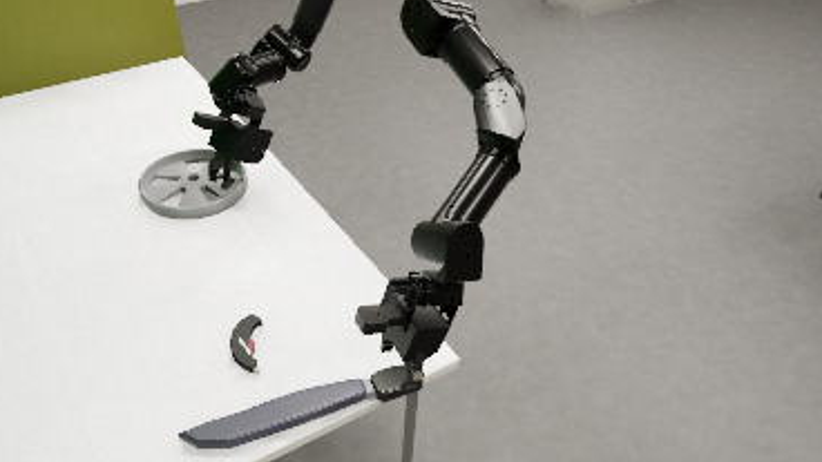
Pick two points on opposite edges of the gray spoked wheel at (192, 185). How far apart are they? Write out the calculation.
Actual size ≈ 29.9 cm
Edge pixels: (139, 185), (247, 185)
Apparent size = 247 − 139 = 108 px
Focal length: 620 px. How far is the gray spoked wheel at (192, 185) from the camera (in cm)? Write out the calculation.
Depth = focal length × actual size / apparent size = 620 × 29.9 / 108 = 171.6 cm
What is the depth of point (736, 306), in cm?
242.9
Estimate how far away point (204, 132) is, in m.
1.918
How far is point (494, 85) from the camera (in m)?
1.078
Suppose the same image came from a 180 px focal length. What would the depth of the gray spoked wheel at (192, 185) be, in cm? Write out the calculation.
Depth = focal length × actual size / apparent size = 180 × 29.9 / 108 = 49.8 cm
